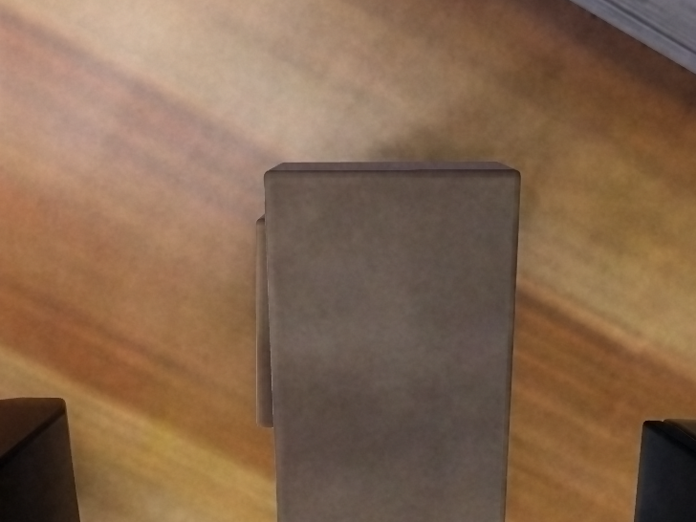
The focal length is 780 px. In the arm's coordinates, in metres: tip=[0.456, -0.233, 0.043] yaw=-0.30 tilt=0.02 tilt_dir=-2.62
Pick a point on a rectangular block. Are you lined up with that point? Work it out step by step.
Rectangular block: pixel (400, 384)
Spot straight below the gripper: (365, 432)
Gap right in the picture ≈ 0.005 m
Gap up in the picture ≈ 0.006 m
Picture right, in the arm's axes = (cos(yaw), sin(yaw)) = (cos(-0.30), sin(-0.30)) = (0.955, -0.296)
Picture up, in the arm's axes = (-sin(yaw), cos(yaw)) = (0.296, 0.955)
Move = gap right × picture right + gap up × picture up = 0.005 × (0.955, -0.296) + 0.006 × (0.296, 0.955) = (0.007, 0.004) m
Goal = tip + move = (0.456, -0.233) + (0.007, 0.004) = (0.463, -0.229) m
Distance to move = √(0.007² + 0.004²) = 0.008 m
Lined up (within 0.02 m)? 0.008 < 0.02, so yes
